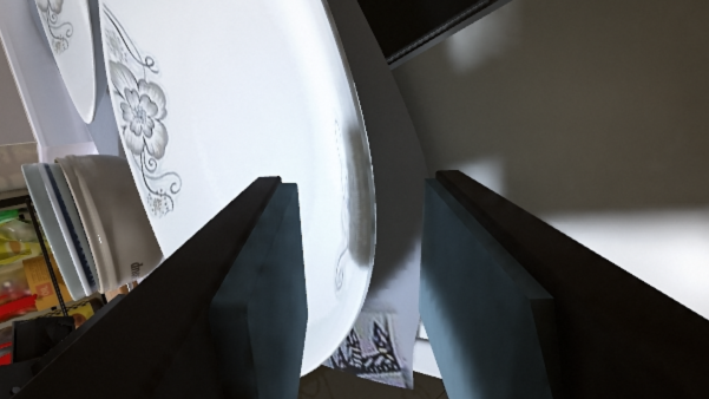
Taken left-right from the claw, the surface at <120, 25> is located one hundred nineteen millimetres to the left.
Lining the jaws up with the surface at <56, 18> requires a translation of two hundred seventy-four millimetres to the left and eighty-seven millimetres up.
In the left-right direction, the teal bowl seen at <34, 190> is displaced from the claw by two hundred twenty-six millimetres to the left.
